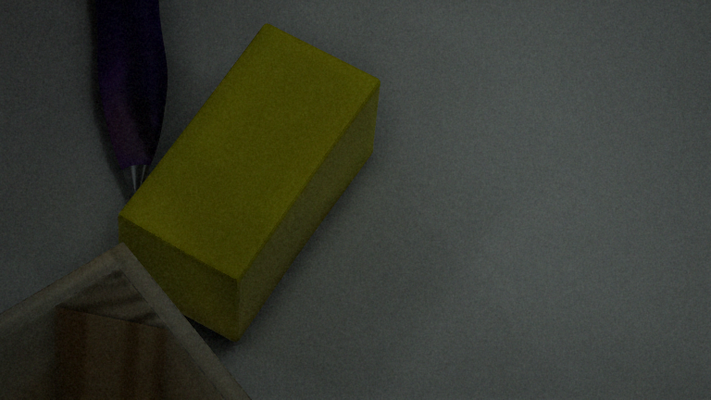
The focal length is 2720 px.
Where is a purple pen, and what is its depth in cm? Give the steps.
Position in the image: (128, 119)
Edge pixels: (100, 98), (166, 96)
Apparent size = sqrt((166 - 100)^2 + (98 - 96)^2) = 66 px
Real size: about 1.5 cm
Depth = focal length * real size / apparent size = 2720 * 1.5 / 66 = 61.8 cm
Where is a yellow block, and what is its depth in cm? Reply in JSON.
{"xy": [253, 204], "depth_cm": 56.5}
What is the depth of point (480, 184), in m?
0.61
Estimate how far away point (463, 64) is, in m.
0.62
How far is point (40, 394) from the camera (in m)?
0.54
